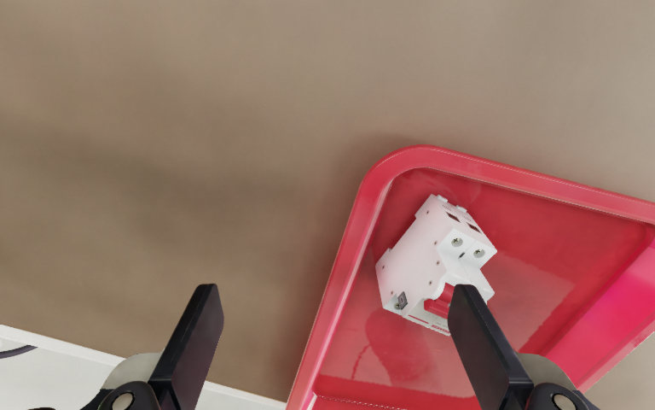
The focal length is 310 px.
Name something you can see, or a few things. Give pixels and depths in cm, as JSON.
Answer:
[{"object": "white circuit breaker", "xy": [418, 288], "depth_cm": 18.9}]

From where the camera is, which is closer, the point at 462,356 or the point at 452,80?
the point at 462,356

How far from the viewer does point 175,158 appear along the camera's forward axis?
21.6 centimetres

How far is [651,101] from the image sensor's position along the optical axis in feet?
0.636

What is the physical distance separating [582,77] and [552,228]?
11.0 cm

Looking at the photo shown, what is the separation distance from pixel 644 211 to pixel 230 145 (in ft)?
0.887

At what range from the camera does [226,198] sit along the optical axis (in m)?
0.231

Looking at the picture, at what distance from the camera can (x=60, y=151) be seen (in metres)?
0.215

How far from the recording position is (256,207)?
0.771 feet

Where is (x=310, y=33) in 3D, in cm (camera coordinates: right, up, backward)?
(-1.0, 9.9, -17.8)

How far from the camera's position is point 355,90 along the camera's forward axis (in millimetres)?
193

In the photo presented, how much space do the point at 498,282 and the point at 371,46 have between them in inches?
8.57

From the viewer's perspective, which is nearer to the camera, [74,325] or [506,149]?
[506,149]

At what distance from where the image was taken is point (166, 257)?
0.259m

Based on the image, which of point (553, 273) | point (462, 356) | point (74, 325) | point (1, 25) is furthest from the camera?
point (74, 325)

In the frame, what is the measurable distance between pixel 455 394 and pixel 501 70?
33.7 cm

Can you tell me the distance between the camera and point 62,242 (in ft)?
0.830

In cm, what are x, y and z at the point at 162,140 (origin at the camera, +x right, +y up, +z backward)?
(-11.3, 4.4, -21.0)
